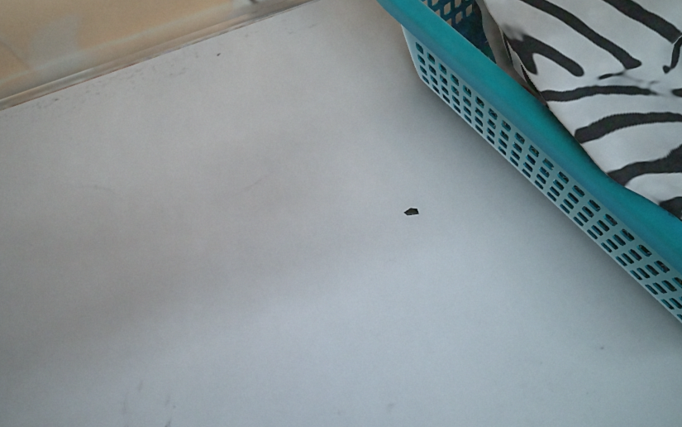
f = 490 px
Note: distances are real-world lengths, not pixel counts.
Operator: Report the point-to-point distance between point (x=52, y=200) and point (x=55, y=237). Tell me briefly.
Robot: The distance separating point (x=52, y=200) and point (x=55, y=237) is roughly 2.9 cm.
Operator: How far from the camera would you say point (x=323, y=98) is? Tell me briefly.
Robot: The z-distance from the camera to point (x=323, y=98) is 36.4 cm.
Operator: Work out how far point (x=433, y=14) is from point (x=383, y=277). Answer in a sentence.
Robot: The segment joining point (x=433, y=14) and point (x=383, y=277) has a length of 15.7 cm.
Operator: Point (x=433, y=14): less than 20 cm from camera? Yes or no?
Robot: No
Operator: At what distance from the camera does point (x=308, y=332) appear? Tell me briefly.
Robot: The depth at point (x=308, y=332) is 30.0 cm.
